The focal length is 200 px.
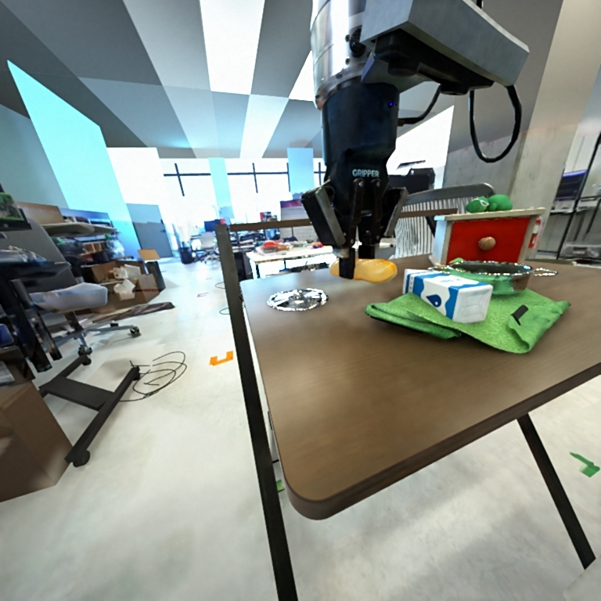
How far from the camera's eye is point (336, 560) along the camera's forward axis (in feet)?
1.735

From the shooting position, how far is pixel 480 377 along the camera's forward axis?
0.149 metres

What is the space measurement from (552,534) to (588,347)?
823mm

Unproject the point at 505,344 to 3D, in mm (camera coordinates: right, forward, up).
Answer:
(181, 179, -39)

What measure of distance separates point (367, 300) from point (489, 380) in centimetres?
17.7

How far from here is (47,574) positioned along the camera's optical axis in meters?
0.541

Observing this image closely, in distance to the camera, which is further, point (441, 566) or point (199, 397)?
point (199, 397)

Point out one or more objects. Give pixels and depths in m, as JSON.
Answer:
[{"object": "wooden chest", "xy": [438, 243], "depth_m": 0.485}, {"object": "metal pot", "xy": [498, 272], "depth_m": 0.326}, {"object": "green cloth", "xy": [525, 309], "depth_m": 0.222}, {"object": "silver pot lid", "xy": [300, 303], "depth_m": 0.310}, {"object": "toy bread loaf", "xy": [379, 275], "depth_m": 0.217}]

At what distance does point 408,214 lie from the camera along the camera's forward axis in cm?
52.4

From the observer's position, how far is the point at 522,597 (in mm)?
460

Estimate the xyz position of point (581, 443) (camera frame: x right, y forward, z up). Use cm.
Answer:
(103.0, 74.5, -52.4)

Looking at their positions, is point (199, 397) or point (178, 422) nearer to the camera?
point (178, 422)

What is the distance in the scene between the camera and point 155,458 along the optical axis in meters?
0.802

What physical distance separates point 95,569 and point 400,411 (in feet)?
3.240

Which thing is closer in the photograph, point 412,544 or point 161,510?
point 412,544

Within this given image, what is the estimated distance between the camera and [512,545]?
0.533m

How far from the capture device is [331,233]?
20.9 cm

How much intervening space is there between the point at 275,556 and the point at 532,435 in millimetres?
663
